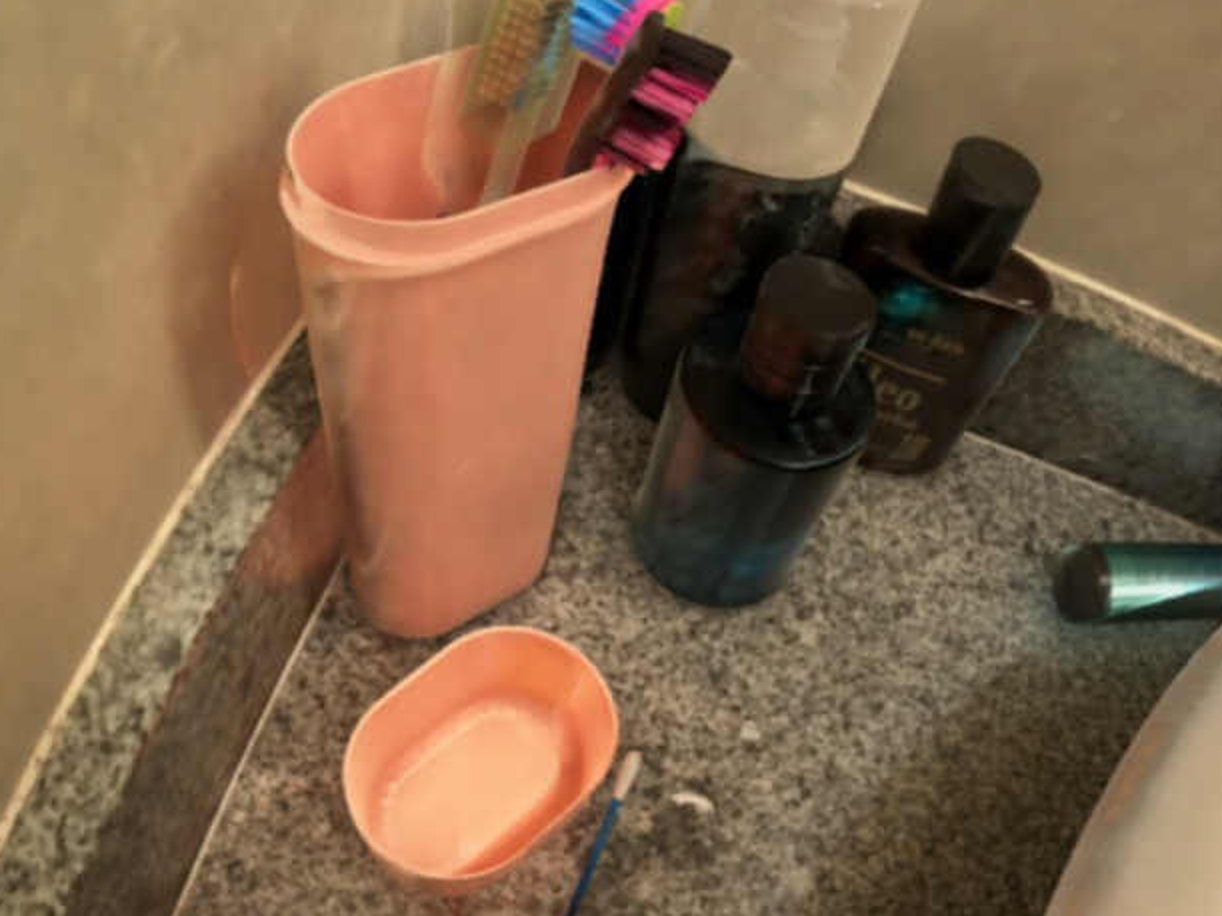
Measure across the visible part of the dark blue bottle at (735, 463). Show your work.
Actual size: about 4.8 cm
Edges: (659, 428), (827, 505)
Size in pixels = sqrt((827 - 659)^2 + (505 - 428)^2) = 185 px
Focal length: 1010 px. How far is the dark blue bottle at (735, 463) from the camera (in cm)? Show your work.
Depth = focal length * actual size / size in pixels = 1010 * 4.8 / 185 = 26.2 cm
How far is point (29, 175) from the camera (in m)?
0.113
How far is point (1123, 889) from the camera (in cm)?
14.9
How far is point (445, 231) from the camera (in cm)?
14.9
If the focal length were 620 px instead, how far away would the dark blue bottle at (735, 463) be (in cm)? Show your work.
Depth = focal length * actual size / size in pixels = 620 * 4.8 / 185 = 16.1 cm
